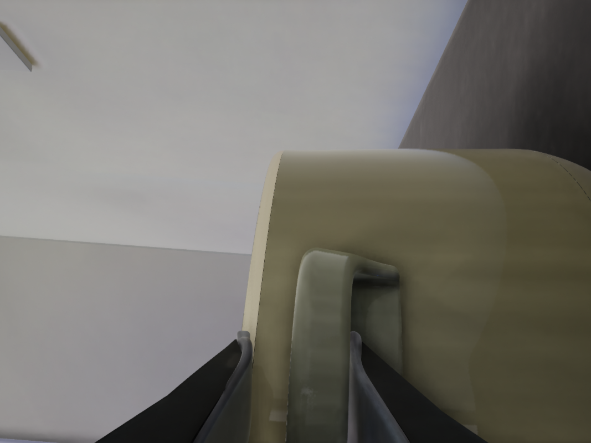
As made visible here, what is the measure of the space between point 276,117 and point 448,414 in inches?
25.61

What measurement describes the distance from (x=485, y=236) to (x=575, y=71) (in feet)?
0.532

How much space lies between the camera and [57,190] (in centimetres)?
116.9

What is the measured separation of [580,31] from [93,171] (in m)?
0.906

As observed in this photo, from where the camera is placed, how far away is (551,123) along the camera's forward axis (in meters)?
0.302

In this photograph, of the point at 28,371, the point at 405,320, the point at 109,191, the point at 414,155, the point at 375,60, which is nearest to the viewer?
the point at 405,320

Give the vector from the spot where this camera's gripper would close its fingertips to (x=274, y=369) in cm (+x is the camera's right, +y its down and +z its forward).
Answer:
(-0.5, 0.4, 0.8)

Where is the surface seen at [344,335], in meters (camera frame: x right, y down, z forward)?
(0.009, 0.022, 0.111)

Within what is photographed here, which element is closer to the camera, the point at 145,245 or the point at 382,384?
the point at 382,384

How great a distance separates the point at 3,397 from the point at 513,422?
1733 mm

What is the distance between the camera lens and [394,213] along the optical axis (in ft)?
0.559

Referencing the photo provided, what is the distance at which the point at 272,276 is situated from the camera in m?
0.155

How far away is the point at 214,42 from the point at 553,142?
1.287 ft

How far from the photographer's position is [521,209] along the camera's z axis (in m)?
0.170

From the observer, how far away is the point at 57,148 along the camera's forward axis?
3.059ft

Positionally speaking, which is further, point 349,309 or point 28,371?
point 28,371

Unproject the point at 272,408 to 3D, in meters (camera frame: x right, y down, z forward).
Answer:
(-0.005, 0.044, 0.138)

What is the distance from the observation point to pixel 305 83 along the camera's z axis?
0.665 metres

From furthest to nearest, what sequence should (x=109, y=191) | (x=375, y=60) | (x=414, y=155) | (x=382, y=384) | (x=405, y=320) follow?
(x=109, y=191) > (x=375, y=60) > (x=414, y=155) > (x=405, y=320) > (x=382, y=384)

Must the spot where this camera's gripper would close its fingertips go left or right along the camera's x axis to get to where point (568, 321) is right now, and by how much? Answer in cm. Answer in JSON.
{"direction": "right", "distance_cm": 6.7}

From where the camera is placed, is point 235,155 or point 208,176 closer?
point 235,155

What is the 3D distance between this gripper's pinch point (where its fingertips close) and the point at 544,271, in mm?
70

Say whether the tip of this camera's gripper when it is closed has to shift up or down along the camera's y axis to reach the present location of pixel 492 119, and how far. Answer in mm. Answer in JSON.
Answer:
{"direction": "up", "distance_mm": 101}

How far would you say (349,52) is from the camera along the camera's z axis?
59.4cm

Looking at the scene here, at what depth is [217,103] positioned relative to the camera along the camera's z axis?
28.82 inches

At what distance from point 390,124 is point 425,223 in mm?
605

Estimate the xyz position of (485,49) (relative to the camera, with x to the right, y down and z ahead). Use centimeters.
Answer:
(14.0, -12.7, 43.0)
